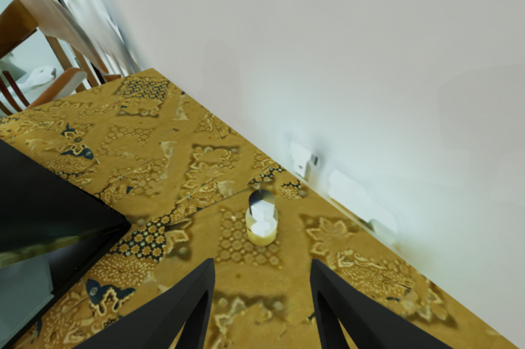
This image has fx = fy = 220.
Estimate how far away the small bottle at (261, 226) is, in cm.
22.0
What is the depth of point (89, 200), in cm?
24.8
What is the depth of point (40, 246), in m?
0.173
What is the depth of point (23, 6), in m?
0.621
